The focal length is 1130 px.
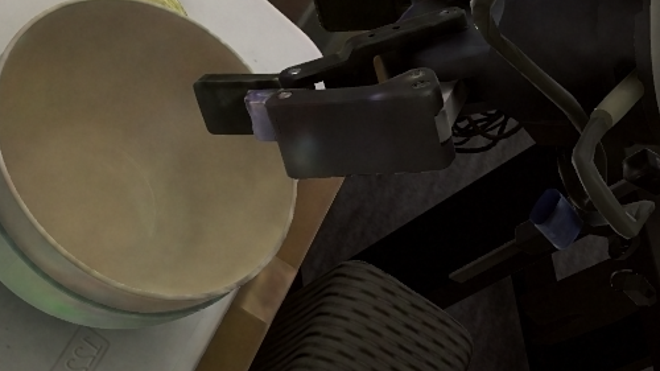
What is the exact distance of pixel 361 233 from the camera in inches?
64.53

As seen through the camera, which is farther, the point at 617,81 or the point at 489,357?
the point at 489,357

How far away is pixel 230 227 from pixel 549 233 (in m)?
0.226

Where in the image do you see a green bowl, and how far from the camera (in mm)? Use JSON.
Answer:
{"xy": [7, 252], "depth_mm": 473}

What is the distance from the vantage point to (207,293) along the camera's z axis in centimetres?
48.6

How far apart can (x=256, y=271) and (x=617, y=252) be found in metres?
0.166

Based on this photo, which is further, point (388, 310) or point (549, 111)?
point (388, 310)

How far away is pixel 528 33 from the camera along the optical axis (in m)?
0.354

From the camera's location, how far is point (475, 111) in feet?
1.220

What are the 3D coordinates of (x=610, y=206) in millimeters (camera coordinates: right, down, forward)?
(73, 6, 294)

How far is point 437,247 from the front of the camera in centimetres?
111.2

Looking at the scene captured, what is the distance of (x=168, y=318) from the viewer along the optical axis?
19.69 inches

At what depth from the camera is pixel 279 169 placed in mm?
551

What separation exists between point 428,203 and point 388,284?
38.79 inches

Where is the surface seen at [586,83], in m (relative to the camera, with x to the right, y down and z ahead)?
(0.080, -0.032, 0.348)

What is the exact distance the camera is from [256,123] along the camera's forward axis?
38.8 cm

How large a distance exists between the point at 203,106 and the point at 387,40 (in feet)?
0.244

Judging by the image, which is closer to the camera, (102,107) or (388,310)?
(102,107)
